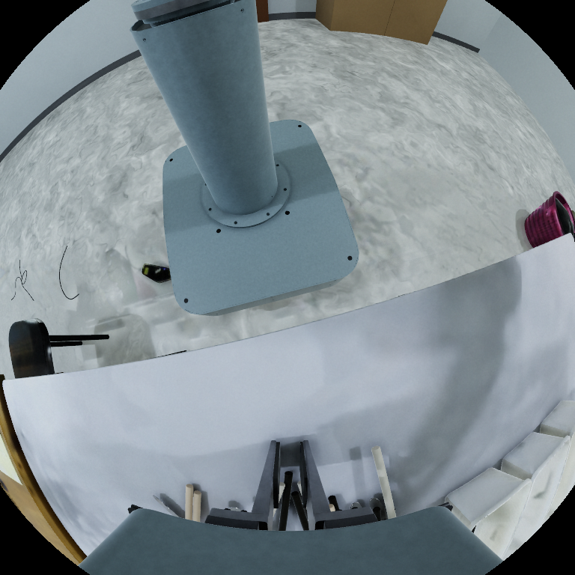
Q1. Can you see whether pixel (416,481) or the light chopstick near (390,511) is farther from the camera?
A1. pixel (416,481)

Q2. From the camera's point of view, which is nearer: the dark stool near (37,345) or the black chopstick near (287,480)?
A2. the black chopstick

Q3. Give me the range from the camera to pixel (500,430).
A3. 16.0 cm

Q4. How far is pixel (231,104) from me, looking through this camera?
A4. 26.4 cm

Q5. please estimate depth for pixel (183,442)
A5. 16.3 cm

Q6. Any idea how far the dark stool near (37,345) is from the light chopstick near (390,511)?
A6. 101.7 cm

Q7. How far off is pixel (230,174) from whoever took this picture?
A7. 42.3 cm

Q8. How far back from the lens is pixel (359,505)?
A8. 14.8 cm

